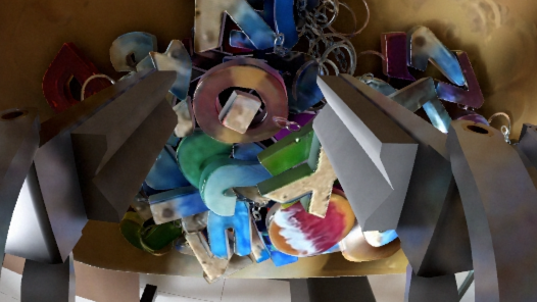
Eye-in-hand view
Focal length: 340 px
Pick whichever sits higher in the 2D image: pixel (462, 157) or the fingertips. the fingertips
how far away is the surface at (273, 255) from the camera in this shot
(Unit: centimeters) 20.5
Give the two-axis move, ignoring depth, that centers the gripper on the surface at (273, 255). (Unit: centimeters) 1.7 right, then 11.8 down
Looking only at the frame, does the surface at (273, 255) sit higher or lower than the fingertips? lower
